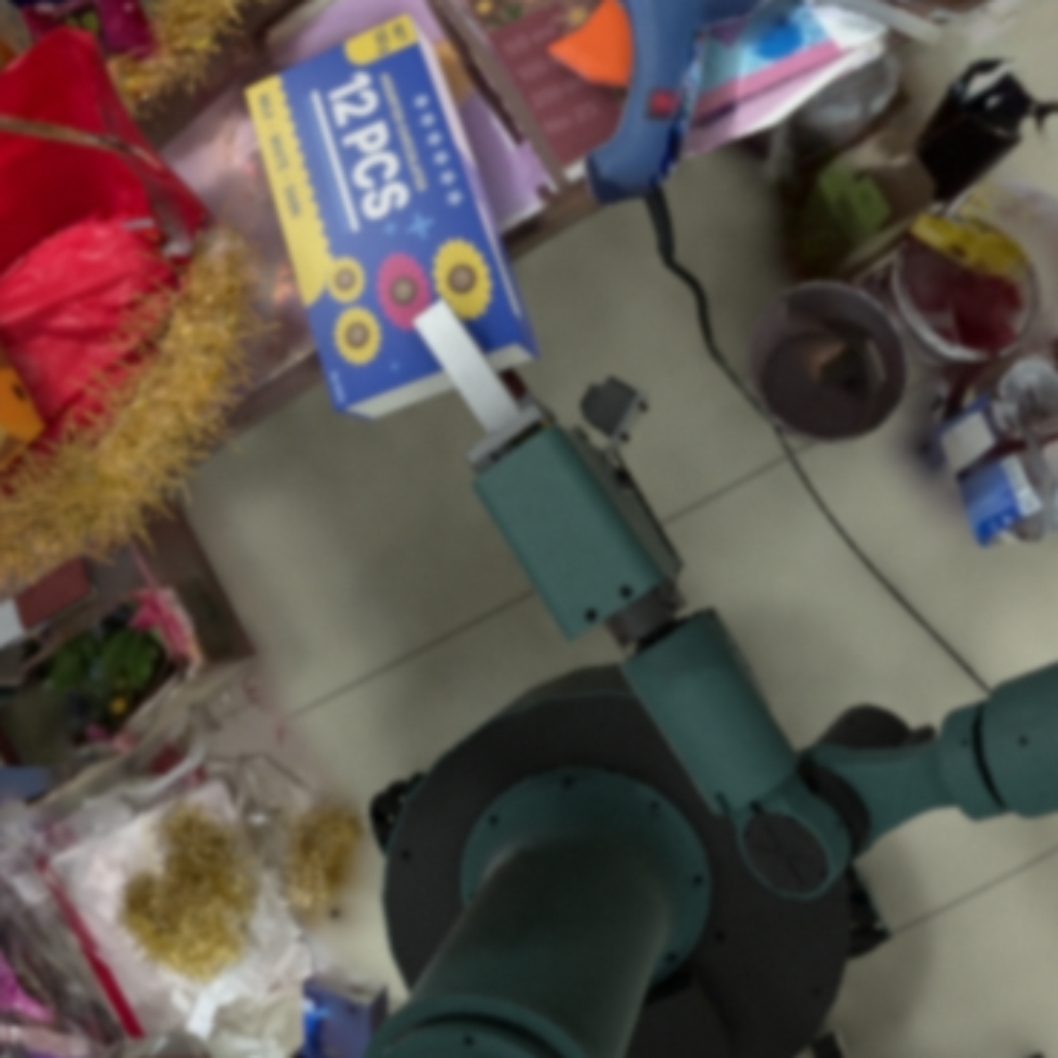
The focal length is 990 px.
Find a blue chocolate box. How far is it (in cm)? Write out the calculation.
Pixel: (379, 240)
Edge pixels: (288, 251), (480, 184)
Size in pixels = sqrt((480 - 288)**2 + (251 - 184)**2) = 203 px
True size ~ 9.8 cm
Distance from the camera = focal length * true size / size in pixels = 990 * 9.8 / 203 = 47.8 cm
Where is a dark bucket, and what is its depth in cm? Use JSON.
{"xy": [820, 379], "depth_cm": 112.1}
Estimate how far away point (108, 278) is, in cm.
44.7
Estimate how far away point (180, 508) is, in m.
1.342
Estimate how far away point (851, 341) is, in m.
1.094
